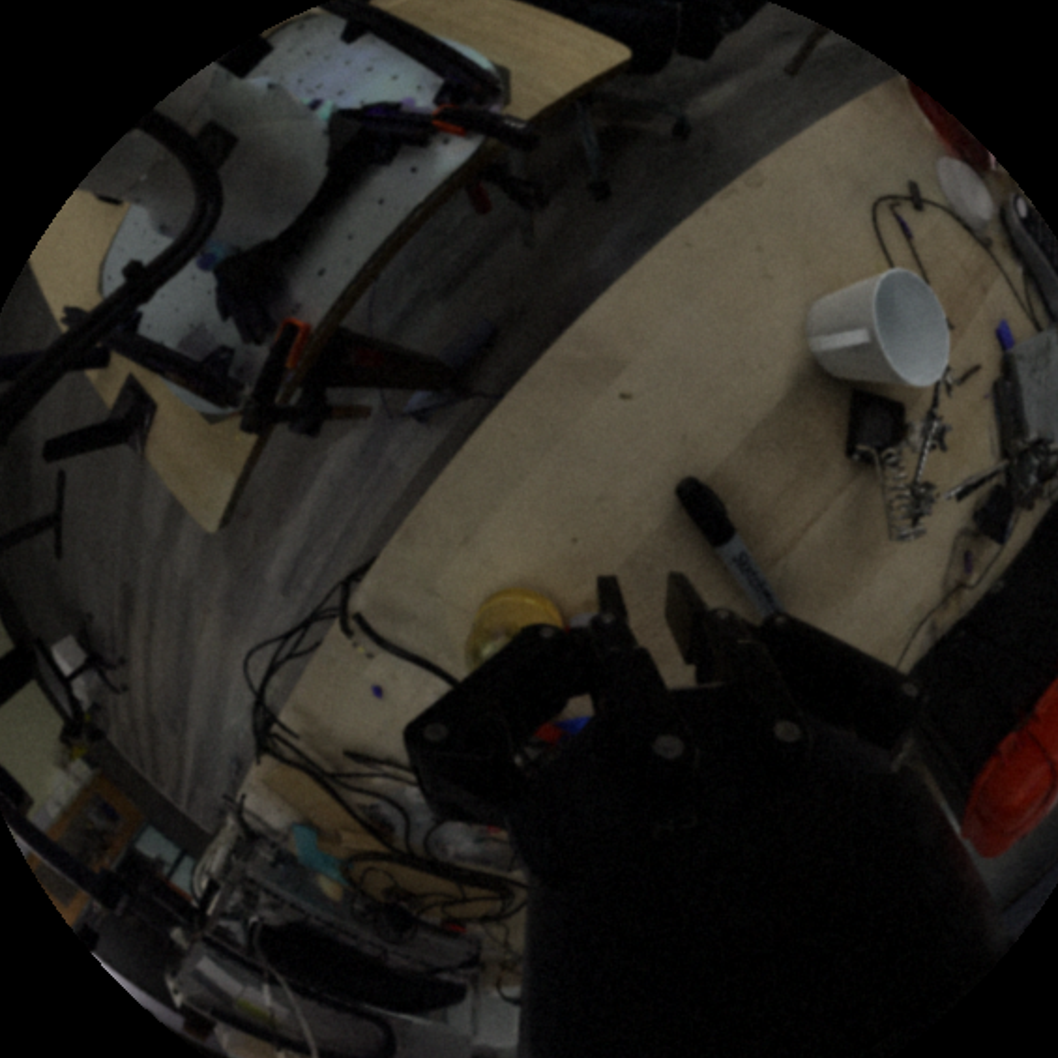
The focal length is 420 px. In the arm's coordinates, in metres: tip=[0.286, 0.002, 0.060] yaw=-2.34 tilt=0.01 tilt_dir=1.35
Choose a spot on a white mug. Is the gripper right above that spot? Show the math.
White mug: pixel (897, 323)
Where the gripper would land: (610, 516)
Gap right in the image ≈ 0.206 m
Gap up in the image ≈ 0.158 m
Image right, in the arm's axes = (cos(yaw), sin(yaw)) = (cos(-2.34), sin(-2.34)) = (-0.696, -0.718)
Image up, in the arm's axes = (-sin(yaw), cos(yaw)) = (0.718, -0.696)
Move = gap right × image right + gap up × image up = 0.206 × (-0.696, -0.718) + 0.158 × (0.718, -0.696) = (-0.030, -0.258) m
New position = tip + move = (0.286, 0.002) + (-0.030, -0.258) = (0.256, -0.256) m
Length of the move = √((-0.030)² + (-0.258)²) = 0.260 m
Lined up (within 0.02 m)? 0.260 ≥ 0.02, so no
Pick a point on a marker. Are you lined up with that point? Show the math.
Marker: pixel (757, 594)
Where the gripper would land: (610, 516)
Gap right in the image ≈ 0.111 m
Gap up in the image ≈ -0.053 m
Image right, in the arm's axes = (cos(yaw), sin(yaw)) = (cos(-2.34), sin(-2.34)) = (-0.696, -0.718)
Image up, in the arm's axes = (-sin(yaw), cos(yaw)) = (0.718, -0.696)
Move = gap right × image right + gap up × image up = 0.111 × (-0.696, -0.718) + (-0.053) × (0.718, -0.696) = (-0.115, -0.043) m
New position = tip + move = (0.286, 0.002) + (-0.115, -0.043) = (0.171, -0.041) m
Length of the move = √((-0.115)² + (-0.043)²) = 0.123 m
Lined up (within 0.02 m)? 0.123 ≥ 0.02, so no
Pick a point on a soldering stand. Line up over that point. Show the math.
Soldering stand: pixel (873, 433)
Where the gripper would land: (610, 516)
Gap right in the image ≈ 0.199 m
Gap up in the image ≈ 0.073 m
Image right, in the arm's axes = (cos(yaw), sin(yaw)) = (cos(-2.34), sin(-2.34)) = (-0.696, -0.718)
Image up, in the arm's axes = (-sin(yaw), cos(yaw)) = (0.718, -0.696)
Move = gap right × image right + gap up × image up = 0.199 × (-0.696, -0.718) + 0.073 × (0.718, -0.696) = (-0.086, -0.194) m
New position = tip + move = (0.286, 0.002) + (-0.086, -0.194) = (0.200, -0.192) m
Length of the move = √((-0.086)² + (-0.194)²) = 0.212 m
Lined up before the move (within 0.02 m)? 0.212 ≥ 0.02, so no
